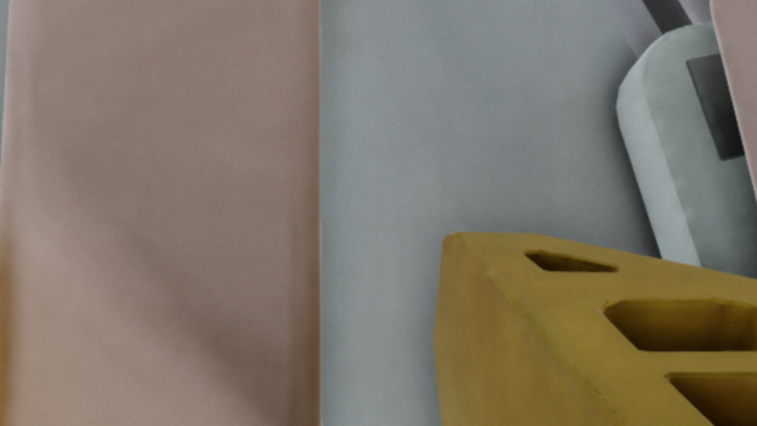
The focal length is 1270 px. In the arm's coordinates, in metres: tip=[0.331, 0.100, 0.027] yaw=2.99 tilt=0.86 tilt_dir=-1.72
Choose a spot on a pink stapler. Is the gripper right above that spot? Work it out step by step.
Pink stapler: pixel (196, 23)
Where the gripper would land: (198, 291)
Offset right in the picture ≈ 0.000 m
Offset up in the picture ≈ 0.017 m
Picture right, in the arm's axes = (cos(yaw), sin(yaw)) = (cos(2.99), sin(2.99)) = (-0.989, 0.151)
Picture up, in the arm's axes = (-sin(yaw), cos(yaw)) = (-0.151, -0.989)
Move = offset right · picture right + offset up · picture up = 0.000 · (-0.989, 0.151) + 0.017 · (-0.151, -0.989) = (-0.003, -0.017) m
New position = tip + move = (0.331, 0.100) + (-0.003, -0.017) = (0.328, 0.083) m
Length of the move = √((-0.003)² + (-0.017)²) = 0.017 m
Lined up (within 0.02 m)? 0.017 < 0.02, so yes
